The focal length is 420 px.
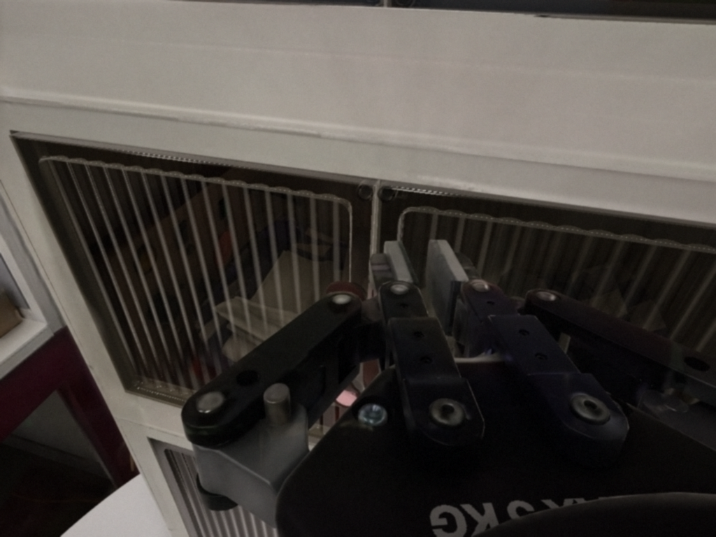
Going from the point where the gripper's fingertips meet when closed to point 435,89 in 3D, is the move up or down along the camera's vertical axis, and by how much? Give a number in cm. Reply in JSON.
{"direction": "up", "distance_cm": 6.2}

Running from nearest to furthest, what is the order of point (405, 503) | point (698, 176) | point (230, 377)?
point (405, 503), point (230, 377), point (698, 176)

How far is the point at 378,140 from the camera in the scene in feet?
0.546

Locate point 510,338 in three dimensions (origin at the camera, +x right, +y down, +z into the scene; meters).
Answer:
(0.036, 0.016, 0.098)

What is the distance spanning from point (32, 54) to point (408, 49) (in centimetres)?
17.0

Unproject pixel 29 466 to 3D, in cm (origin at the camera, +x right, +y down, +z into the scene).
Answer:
(-106.6, 64.4, 137.0)

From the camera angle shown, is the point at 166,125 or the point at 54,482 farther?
the point at 54,482

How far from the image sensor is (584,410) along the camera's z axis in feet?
0.241

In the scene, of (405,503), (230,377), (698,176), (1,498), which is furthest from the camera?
(1,498)

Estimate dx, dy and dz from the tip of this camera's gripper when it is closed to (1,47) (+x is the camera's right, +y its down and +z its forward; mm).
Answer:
(-184, -99, 18)

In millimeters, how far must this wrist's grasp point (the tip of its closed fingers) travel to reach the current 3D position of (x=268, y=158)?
78

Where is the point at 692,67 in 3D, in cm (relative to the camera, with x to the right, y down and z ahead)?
(10.0, -6.0, 12.7)

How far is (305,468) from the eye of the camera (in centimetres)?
7.2

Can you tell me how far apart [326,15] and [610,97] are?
9.9cm

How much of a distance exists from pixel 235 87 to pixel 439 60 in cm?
8.2

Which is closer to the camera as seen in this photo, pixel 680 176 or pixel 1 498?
pixel 680 176

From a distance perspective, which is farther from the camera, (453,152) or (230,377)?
(453,152)

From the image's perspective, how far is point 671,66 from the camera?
128 mm

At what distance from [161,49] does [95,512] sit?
0.621m

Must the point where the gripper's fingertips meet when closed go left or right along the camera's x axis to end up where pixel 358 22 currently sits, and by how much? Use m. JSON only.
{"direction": "left", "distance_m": 0.022}

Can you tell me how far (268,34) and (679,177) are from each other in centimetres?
15.3

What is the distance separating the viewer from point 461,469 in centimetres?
7.0

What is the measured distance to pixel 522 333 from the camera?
101mm

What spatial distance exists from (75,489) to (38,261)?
1417 mm

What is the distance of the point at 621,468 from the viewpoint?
2.92 inches

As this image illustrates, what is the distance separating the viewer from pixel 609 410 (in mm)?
75

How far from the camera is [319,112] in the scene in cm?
16.7
